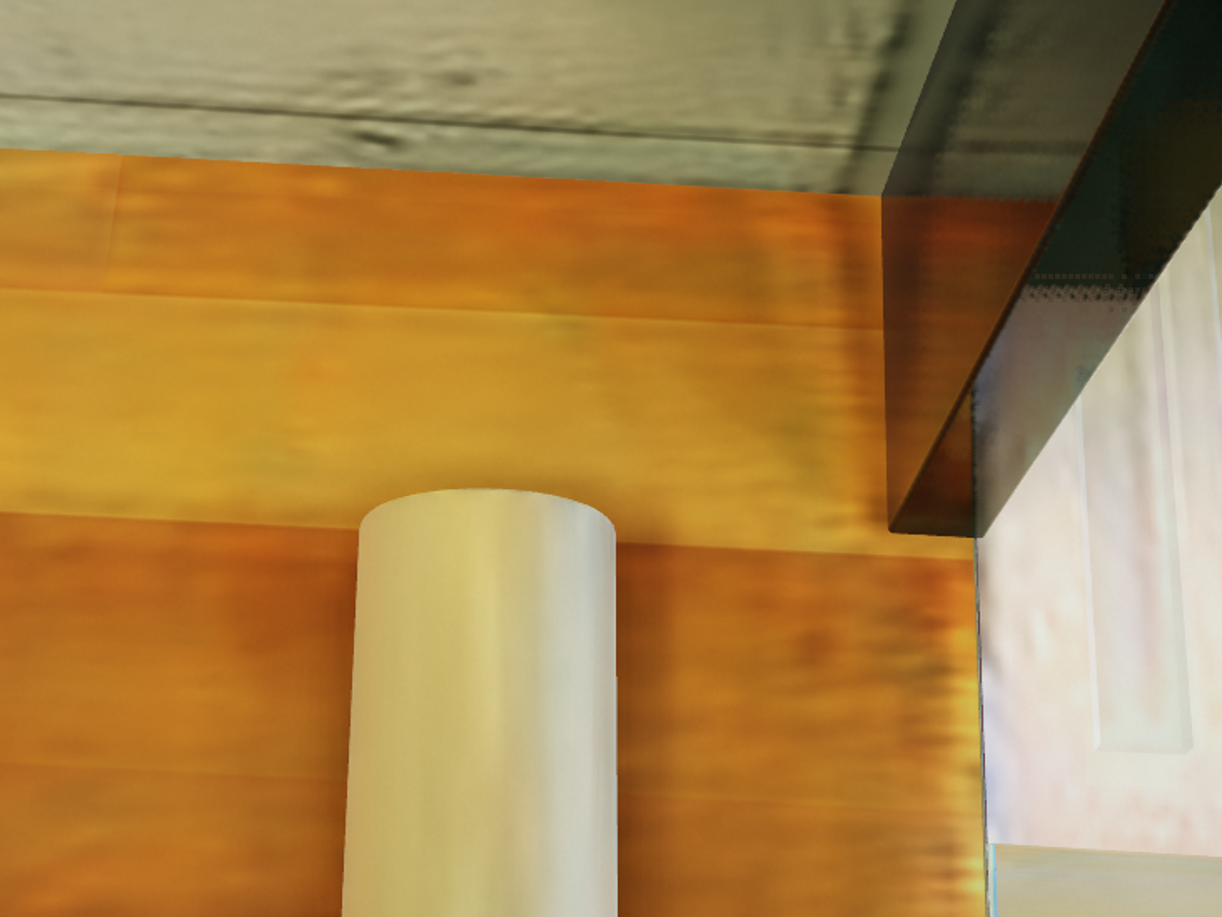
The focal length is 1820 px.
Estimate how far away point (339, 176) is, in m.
0.237
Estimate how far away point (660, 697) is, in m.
0.214
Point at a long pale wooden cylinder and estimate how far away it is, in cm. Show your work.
Position in the image: (489, 779)
Edges: (350, 730), (615, 730)
Size in pixels = 615 − 350 = 265 px
Physical size ≈ 2.8 cm
Distance from the camera = focal length × physical size / size in pixels = 1820 × 2.8 / 265 = 19.2 cm
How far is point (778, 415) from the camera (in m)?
0.226
